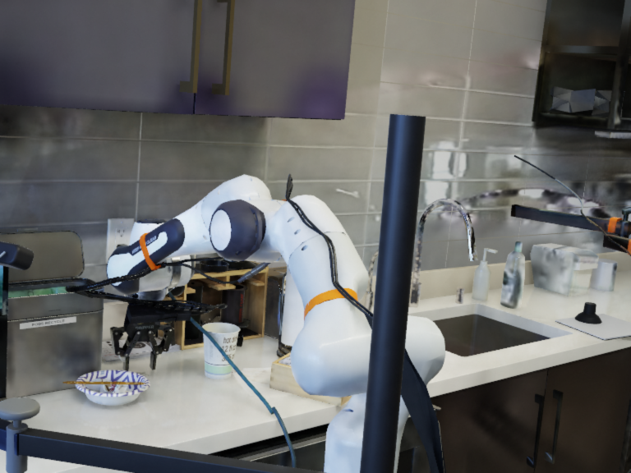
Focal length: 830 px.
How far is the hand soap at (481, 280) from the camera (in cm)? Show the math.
Physical size ≈ 18.3 cm
Endpoints: (478, 300), (488, 248)
Apparent size = √((488 − 478)² + (300 − 248)²) = 53 px
Depth = focal length × physical size ÷ apparent size = 830 × 18.3 ÷ 53 = 286.6 cm
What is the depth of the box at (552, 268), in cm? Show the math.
Physical size ≈ 21.7 cm
Endpoints: (531, 265), (590, 274)
Apparent size = √((590 − 531)² + (274 − 265)²) = 60 px
Depth = focal length × physical size ÷ apparent size = 830 × 21.7 ÷ 60 = 300.2 cm
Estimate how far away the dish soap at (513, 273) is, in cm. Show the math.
Physical size ≈ 22.9 cm
Endpoints: (510, 308), (517, 241)
Apparent size = √((517 − 510)² + (308 − 241)²) = 67 px
Depth = focal length × physical size ÷ apparent size = 830 × 22.9 ÷ 67 = 283.7 cm
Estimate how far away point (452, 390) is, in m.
2.073
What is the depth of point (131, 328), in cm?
184.5
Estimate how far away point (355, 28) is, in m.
2.455
